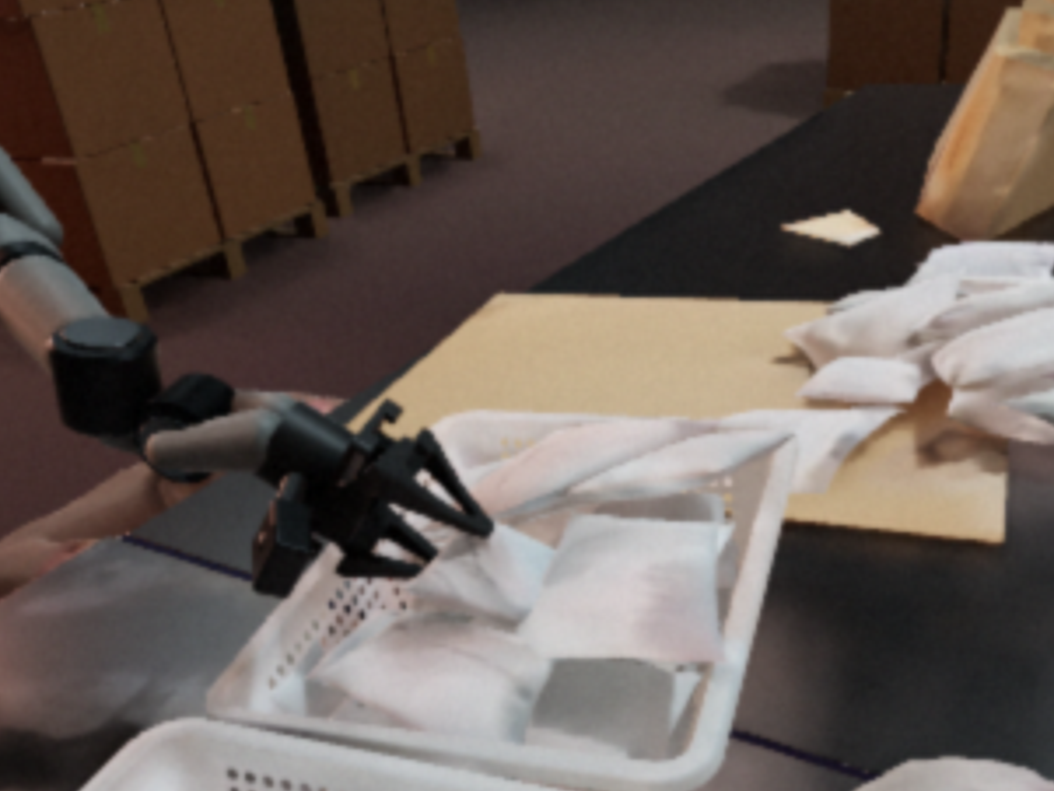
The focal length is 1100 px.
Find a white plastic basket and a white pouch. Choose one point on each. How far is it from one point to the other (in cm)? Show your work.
White plastic basket: at (201, 761), depth ≈ 61.5 cm
White pouch: at (467, 572), depth ≈ 67.4 cm
Gap across the image ≈ 17.7 cm
Depth gap = 67.4 - 61.5 = 5.9 cm
Straight-line distance = √(gap across the image² + depth gap²) = √(17.7² + 5.9²) = 18.7 cm
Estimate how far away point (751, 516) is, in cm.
88.2
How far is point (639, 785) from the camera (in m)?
0.547
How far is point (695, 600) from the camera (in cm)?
63.7
